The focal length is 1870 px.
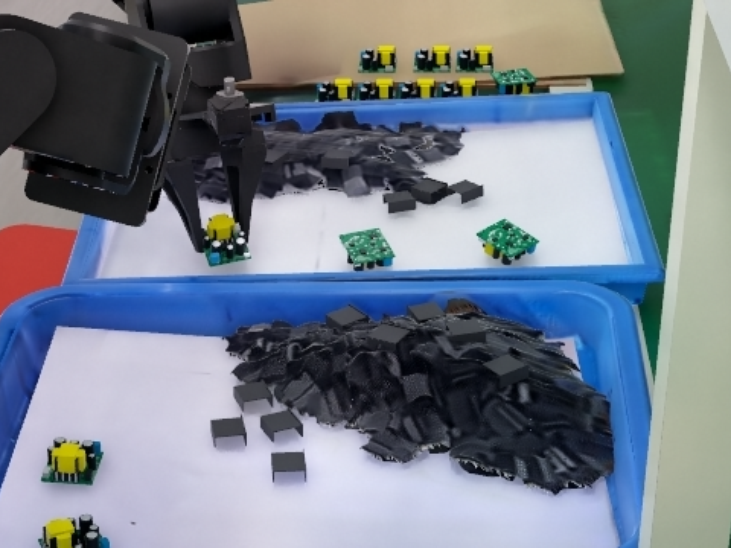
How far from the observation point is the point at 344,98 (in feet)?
5.634

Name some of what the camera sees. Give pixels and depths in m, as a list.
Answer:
- dark grey bracket (422, 186): 1.506 m
- green circuit board (367, 250): 1.388 m

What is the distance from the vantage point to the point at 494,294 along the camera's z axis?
4.264 ft

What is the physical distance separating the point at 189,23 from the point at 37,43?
1.721 feet

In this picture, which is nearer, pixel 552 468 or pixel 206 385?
pixel 552 468

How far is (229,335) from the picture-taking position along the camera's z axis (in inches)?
51.94

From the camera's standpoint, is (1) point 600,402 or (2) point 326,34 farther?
(2) point 326,34

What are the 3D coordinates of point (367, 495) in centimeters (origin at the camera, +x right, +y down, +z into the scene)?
(0.1, 13.5, 113.8)

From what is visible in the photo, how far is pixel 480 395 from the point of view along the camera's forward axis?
1181 mm

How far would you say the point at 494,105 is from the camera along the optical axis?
1619 millimetres

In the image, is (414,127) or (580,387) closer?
(580,387)

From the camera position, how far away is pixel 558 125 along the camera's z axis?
1.621 m

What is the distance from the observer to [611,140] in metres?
1.531

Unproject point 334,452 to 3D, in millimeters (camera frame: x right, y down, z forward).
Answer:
(-20, 113, 1183)

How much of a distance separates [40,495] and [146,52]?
34.6cm

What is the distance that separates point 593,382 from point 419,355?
130 mm

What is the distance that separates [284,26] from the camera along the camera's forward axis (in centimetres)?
188.4

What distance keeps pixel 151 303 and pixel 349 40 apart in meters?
0.604
